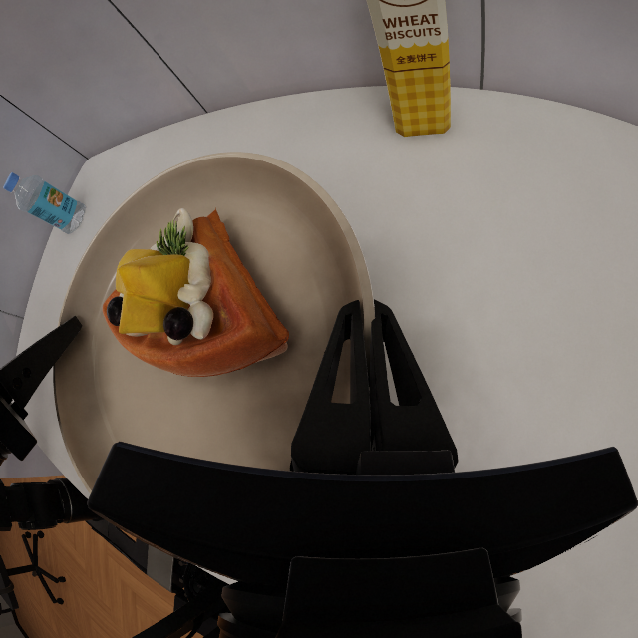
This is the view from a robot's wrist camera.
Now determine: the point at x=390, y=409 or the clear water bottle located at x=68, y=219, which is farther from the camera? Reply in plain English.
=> The clear water bottle located at x=68, y=219, it's more distant.
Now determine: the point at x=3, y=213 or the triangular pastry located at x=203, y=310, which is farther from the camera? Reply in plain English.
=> The point at x=3, y=213, it's more distant.
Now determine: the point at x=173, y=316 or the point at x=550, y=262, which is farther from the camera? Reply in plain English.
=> The point at x=550, y=262, it's more distant.
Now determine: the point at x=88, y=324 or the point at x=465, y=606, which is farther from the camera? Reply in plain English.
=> The point at x=88, y=324, it's more distant.
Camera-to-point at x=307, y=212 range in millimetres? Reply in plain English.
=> About 148 mm.
